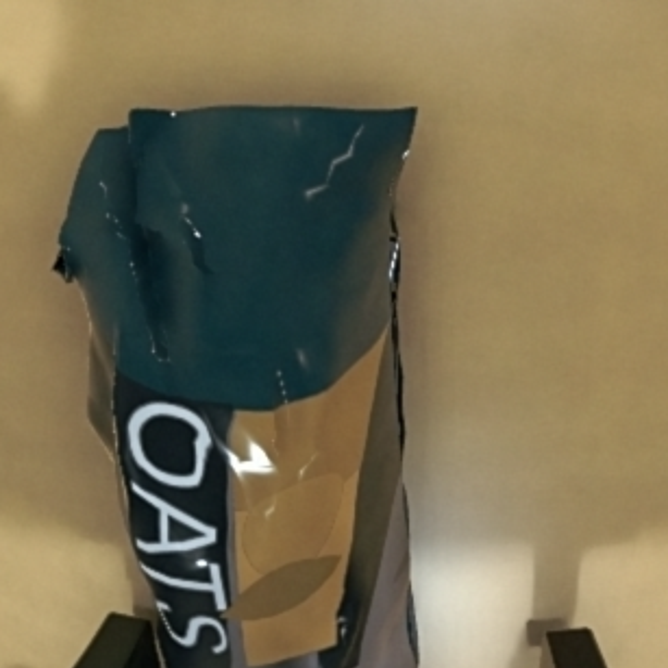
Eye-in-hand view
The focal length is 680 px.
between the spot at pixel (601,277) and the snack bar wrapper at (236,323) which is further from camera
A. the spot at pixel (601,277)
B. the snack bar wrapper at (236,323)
A
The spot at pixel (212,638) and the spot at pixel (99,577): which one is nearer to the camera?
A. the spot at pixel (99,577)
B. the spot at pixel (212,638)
B
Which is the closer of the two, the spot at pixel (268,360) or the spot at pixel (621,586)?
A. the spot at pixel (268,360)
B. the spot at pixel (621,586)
A
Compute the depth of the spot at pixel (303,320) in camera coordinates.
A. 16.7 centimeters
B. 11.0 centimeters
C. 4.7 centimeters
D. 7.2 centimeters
D
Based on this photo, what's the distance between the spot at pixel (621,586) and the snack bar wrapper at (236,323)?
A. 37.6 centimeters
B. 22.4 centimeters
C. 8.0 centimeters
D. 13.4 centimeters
C
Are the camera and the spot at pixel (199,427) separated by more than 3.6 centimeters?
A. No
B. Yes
B
